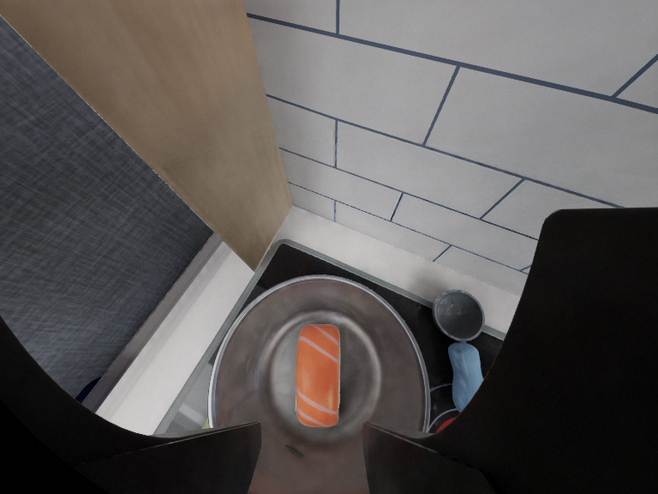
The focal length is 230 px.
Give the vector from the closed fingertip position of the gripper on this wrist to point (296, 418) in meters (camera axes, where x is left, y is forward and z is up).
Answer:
(0.015, 0.059, -0.038)

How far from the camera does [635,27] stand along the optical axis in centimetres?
6.3

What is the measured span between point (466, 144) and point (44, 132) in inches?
9.79

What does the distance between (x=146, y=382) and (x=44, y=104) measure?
0.20 metres

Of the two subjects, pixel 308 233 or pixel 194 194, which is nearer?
pixel 194 194

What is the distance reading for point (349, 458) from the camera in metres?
0.14

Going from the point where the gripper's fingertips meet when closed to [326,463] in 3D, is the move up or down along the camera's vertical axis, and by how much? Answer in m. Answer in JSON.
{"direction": "down", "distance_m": 0.053}

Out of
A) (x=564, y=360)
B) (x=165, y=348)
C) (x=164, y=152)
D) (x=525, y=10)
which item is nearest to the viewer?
(x=564, y=360)

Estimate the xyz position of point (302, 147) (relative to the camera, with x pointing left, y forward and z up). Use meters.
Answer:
(0.018, 0.160, 0.069)

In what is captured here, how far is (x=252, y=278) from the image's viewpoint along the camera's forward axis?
0.20 metres

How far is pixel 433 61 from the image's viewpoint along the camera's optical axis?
0.291 feet

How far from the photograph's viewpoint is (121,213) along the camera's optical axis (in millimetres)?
207

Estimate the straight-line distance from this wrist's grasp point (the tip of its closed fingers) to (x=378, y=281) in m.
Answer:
0.12

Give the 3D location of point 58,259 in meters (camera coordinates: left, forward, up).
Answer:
(0.208, 0.179, -0.010)

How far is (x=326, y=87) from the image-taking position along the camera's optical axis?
116mm

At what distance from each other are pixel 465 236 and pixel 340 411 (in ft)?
0.49

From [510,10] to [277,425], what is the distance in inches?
8.99

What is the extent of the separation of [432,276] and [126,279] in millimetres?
299

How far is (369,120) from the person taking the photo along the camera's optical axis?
0.397 feet

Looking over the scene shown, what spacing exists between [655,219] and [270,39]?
0.466ft

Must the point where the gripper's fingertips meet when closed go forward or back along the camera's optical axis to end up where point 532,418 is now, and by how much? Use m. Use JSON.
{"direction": "back", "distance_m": 0.079}

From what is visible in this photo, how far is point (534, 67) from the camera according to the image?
0.256ft

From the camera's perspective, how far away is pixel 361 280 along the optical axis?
0.657 feet

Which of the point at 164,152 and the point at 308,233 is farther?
the point at 308,233

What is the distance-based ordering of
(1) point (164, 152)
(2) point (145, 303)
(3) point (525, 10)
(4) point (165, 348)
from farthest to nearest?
(2) point (145, 303)
(4) point (165, 348)
(1) point (164, 152)
(3) point (525, 10)

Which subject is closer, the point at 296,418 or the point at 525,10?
the point at 525,10

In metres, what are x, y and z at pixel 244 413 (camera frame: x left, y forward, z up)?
(0.053, 0.146, -0.105)
